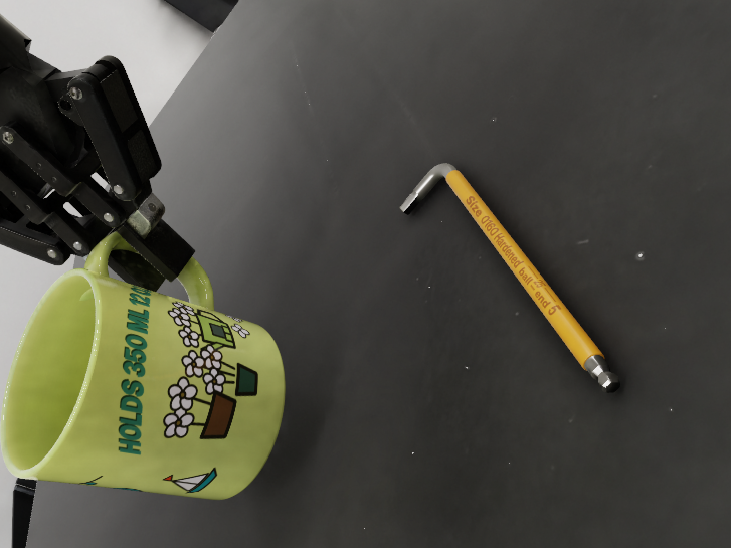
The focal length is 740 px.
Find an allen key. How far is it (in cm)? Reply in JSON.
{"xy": [512, 253], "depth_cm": 28.7}
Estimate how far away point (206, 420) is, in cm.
30.2
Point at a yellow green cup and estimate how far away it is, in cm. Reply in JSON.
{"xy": [151, 426], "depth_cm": 28.8}
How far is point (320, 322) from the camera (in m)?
0.390
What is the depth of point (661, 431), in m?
0.214
